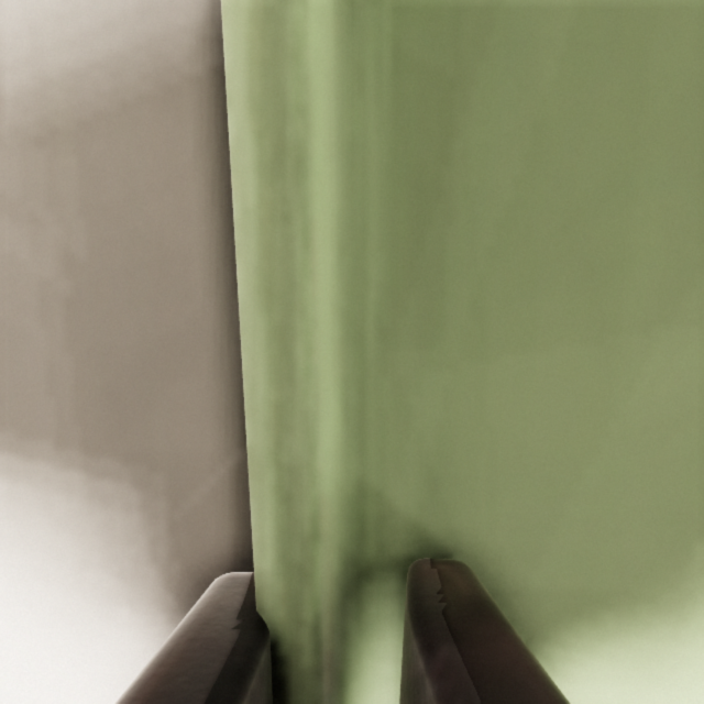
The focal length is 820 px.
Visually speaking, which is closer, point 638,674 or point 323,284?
point 323,284

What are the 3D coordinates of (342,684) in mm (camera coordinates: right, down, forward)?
(-1, 29, 71)

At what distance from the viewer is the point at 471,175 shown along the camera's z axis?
61 millimetres

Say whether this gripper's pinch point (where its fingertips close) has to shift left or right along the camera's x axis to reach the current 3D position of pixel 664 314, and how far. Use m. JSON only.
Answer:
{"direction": "right", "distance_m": 0.026}

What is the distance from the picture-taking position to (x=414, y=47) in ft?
0.19

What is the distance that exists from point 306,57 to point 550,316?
0.03 meters

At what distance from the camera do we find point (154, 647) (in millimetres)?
77

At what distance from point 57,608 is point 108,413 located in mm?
20

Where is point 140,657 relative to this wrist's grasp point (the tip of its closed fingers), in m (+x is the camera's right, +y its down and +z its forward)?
(-0.019, 0.002, 0.003)

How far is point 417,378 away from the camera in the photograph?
6.6 centimetres

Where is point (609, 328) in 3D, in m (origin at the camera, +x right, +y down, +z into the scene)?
(0.021, -0.002, 0.066)

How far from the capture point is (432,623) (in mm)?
57

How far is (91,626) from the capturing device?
0.08 metres

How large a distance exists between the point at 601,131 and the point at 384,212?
1.7cm

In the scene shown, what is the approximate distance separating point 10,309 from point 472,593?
0.04 meters

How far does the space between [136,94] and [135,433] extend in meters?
0.03

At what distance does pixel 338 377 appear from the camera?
0.06 metres

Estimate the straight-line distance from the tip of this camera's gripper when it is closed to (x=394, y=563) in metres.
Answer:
0.01

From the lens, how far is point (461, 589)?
63 millimetres

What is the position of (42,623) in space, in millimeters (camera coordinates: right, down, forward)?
(-28, 25, 75)

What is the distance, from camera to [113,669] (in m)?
0.08

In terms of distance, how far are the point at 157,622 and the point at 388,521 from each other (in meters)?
0.02
